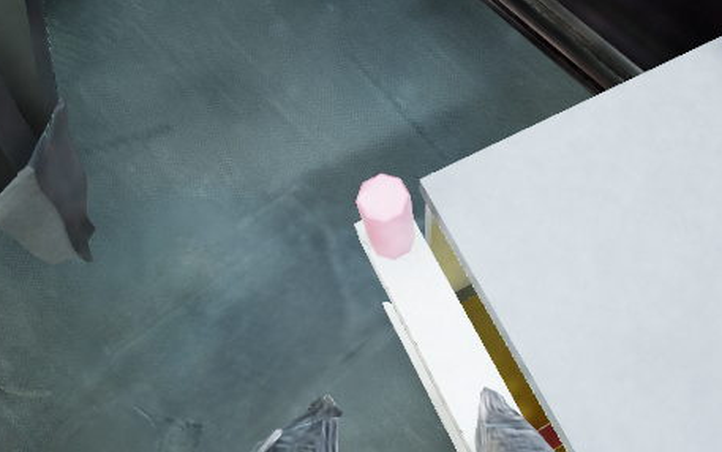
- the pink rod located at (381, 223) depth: 163 mm.
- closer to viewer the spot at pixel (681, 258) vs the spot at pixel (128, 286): The spot at pixel (681, 258).
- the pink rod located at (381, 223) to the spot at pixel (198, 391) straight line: 199 mm.
